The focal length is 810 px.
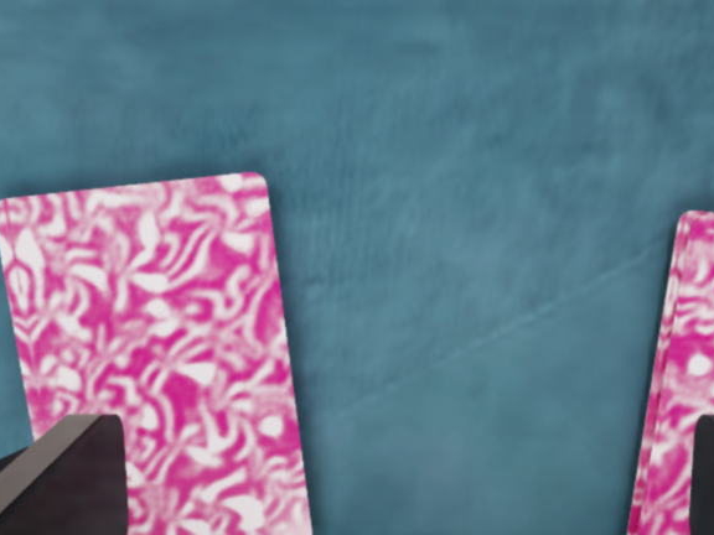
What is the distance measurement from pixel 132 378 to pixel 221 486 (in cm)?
3.1

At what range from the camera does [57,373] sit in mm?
177

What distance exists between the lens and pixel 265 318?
175 mm

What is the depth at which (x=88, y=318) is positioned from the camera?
0.574ft

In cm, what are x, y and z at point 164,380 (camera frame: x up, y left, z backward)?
(-2.4, 4.2, -17.7)

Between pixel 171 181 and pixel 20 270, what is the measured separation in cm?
3.7

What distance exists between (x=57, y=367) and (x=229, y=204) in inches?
2.01

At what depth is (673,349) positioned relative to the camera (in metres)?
0.173

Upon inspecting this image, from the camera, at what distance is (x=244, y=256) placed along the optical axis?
0.567 feet

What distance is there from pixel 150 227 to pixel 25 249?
0.026m

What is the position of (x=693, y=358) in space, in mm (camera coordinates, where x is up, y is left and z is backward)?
(-20, -73, -173)

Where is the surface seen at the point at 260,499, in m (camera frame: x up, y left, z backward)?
(-0.051, 0.021, -0.181)

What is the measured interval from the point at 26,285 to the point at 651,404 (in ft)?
0.451

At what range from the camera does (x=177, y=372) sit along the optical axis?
17.7cm

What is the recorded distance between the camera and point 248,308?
175mm

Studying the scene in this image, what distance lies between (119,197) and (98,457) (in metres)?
0.073

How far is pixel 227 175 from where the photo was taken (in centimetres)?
17.0

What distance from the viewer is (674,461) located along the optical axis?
176mm
